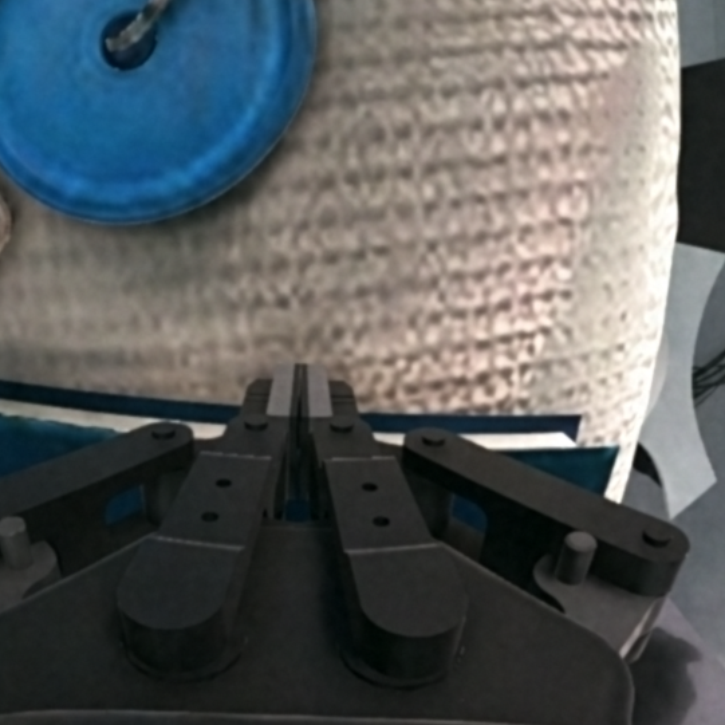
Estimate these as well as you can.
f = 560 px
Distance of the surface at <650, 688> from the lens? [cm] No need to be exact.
39 cm.

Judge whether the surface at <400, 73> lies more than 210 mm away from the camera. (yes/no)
No.

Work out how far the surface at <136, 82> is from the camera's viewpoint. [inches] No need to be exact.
5 in.

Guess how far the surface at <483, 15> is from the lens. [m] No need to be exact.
0.14 m.

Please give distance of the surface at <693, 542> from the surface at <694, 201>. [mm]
1272 mm.

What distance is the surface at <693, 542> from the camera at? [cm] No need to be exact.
127 cm.

